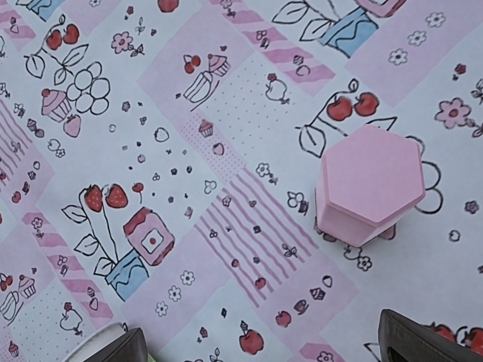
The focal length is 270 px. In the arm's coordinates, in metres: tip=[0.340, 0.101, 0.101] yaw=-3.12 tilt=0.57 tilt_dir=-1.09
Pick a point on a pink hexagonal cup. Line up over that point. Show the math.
Pink hexagonal cup: at (376, 192)
Where the gripper would land: (305, 283)
Gap right in the image ≈ 0.050 m
Gap up in the image ≈ 0.055 m
Image right, in the arm's axes = (cos(yaw), sin(yaw)) = (cos(-3.12), sin(-3.12)) = (-1.000, -0.022)
Image up, in the arm's axes = (-sin(yaw), cos(yaw)) = (0.022, -1.000)
Move = gap right · image right + gap up · image up = 0.050 · (-1.000, -0.022) + 0.055 · (0.022, -1.000) = (-0.049, -0.056) m
Goal = tip + move = (0.340, 0.101) + (-0.049, -0.056) = (0.291, 0.045) m
Distance to move = √((-0.049)² + (-0.056)²) = 0.074 m
Lined up already (within 0.02 m)? 0.074 ≥ 0.02, so no
